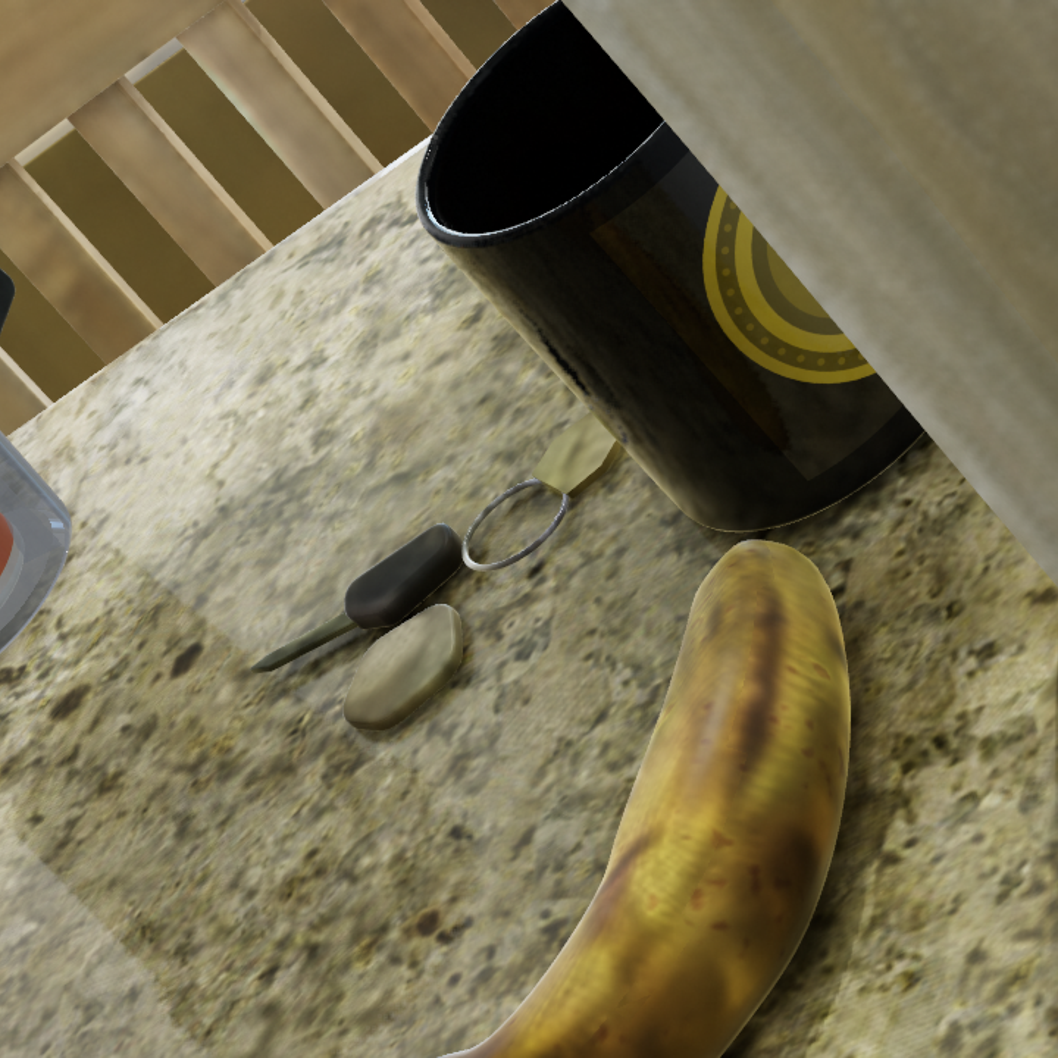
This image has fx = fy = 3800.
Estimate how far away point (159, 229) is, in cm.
200.8
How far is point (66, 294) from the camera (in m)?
1.236
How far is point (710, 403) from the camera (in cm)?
80.2
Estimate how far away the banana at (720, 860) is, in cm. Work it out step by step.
Real size: about 4.1 cm
Edge pixels: (625, 808), (813, 912)
Size in the image = sqrt((813 - 625)^2 + (912 - 808)^2) = 215 px
Distance from the camera = focal length * real size / size in the image = 3800 * 4.1 / 215 = 72.5 cm
